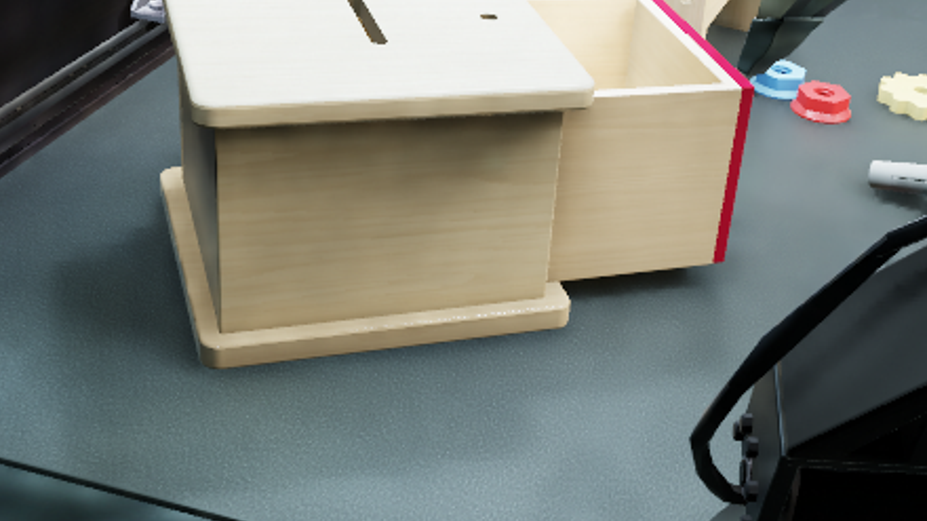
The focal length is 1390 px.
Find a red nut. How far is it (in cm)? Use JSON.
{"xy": [835, 100], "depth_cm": 81.1}
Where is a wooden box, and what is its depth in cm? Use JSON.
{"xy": [462, 216], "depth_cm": 55.2}
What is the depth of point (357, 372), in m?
0.545
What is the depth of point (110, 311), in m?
0.563
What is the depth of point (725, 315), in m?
0.613
